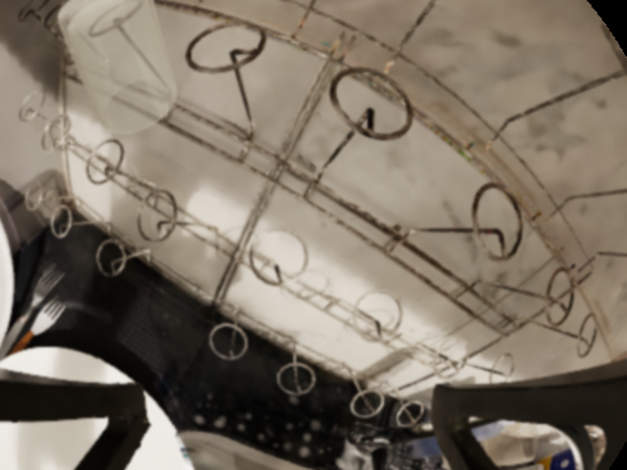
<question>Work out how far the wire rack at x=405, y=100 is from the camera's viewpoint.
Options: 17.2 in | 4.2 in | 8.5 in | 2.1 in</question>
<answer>4.2 in</answer>
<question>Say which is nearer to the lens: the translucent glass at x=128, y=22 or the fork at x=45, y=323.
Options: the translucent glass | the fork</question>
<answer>the translucent glass</answer>
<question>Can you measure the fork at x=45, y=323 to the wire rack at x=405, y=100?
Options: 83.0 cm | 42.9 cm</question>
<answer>42.9 cm</answer>
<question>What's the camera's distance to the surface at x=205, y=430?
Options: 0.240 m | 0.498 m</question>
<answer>0.240 m</answer>
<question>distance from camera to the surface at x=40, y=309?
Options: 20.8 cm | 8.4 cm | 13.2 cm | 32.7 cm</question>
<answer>20.8 cm</answer>
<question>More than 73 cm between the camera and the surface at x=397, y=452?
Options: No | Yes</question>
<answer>No</answer>
